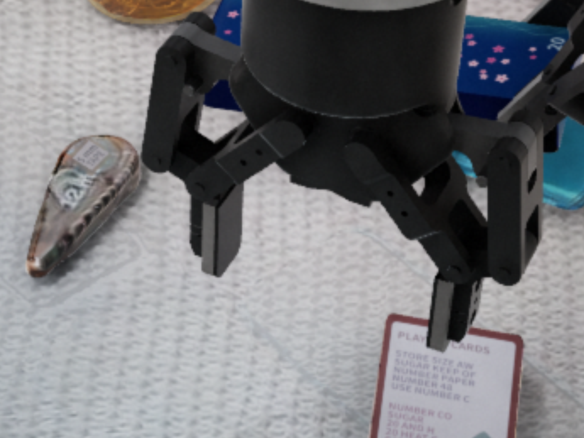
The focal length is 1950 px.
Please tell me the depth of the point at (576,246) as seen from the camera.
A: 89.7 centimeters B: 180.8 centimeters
A: 89.7 centimeters
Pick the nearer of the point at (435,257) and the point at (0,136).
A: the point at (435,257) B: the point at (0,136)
A: the point at (435,257)
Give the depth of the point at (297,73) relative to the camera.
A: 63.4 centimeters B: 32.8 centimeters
A: 63.4 centimeters
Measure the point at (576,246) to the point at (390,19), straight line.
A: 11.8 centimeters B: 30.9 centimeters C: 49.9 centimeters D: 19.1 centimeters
B: 30.9 centimeters
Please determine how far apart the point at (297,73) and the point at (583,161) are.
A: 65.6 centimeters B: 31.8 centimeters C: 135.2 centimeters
B: 31.8 centimeters
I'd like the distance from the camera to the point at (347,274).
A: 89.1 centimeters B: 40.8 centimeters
A: 89.1 centimeters
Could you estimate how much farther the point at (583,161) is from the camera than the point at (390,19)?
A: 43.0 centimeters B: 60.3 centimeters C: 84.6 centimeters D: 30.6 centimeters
D: 30.6 centimeters
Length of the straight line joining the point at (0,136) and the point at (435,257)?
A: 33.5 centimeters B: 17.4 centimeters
A: 33.5 centimeters
